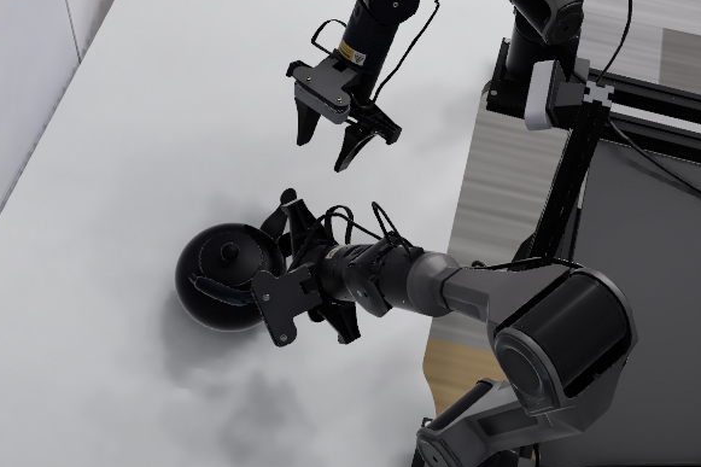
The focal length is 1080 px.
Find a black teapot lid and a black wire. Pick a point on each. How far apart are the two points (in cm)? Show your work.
Black teapot lid: at (237, 262), depth ≈ 126.8 cm
Black wire: at (602, 465), depth ≈ 122.9 cm
Offset in the image plane ≈ 47.7 cm
Depth offset = 126.8 - 122.9 = 3.9 cm
Total distance = sqrt(offset in the image plane^2 + depth offset^2) = sqrt(47.7^2 + 3.9^2) = 47.9 cm
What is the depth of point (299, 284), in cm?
109.5
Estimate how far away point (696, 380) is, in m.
1.32
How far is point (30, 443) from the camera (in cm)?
121.3
